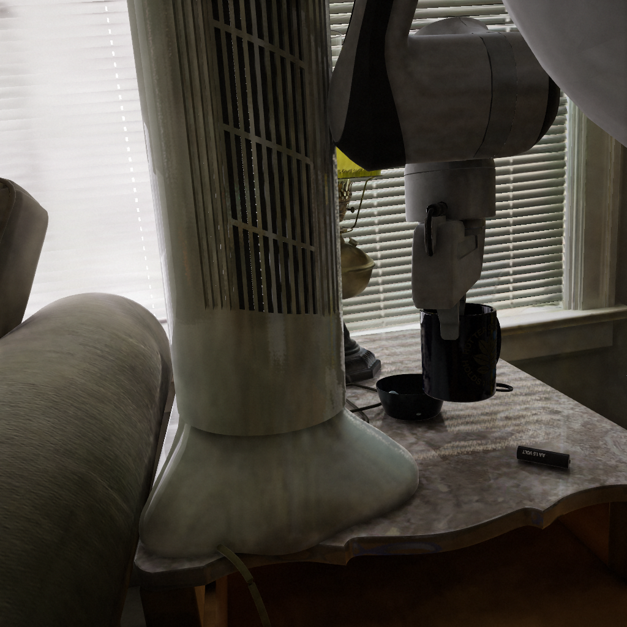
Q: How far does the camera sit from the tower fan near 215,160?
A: about 0.400 metres
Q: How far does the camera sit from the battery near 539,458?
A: about 0.547 metres
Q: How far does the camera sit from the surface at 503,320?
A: about 1.242 metres
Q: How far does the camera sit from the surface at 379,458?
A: about 0.508 metres
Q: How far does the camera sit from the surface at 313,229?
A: about 0.431 metres
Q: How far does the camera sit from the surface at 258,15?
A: about 0.380 metres
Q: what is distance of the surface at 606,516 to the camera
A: about 0.556 metres
